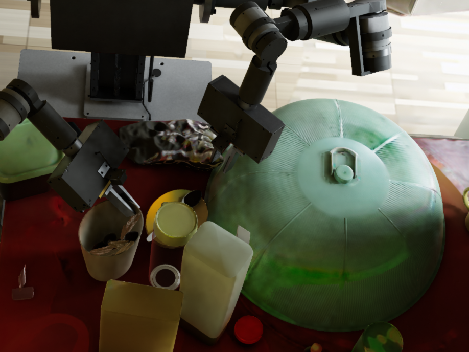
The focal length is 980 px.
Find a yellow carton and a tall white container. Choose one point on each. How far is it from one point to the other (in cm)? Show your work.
Yellow carton: at (131, 326), depth ≈ 167.1 cm
Tall white container: at (204, 292), depth ≈ 172.7 cm
Difference in the image plane ≈ 12.7 cm
Depth difference = 172.7 - 167.1 = 5.6 cm
Straight-line distance = √(difference in the image plane² + depth difference²) = √(12.7² + 5.6²) = 13.9 cm
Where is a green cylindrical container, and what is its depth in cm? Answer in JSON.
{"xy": [379, 336], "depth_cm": 189.4}
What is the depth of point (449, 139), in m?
2.318
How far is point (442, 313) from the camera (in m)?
2.060
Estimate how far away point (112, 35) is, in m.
2.085
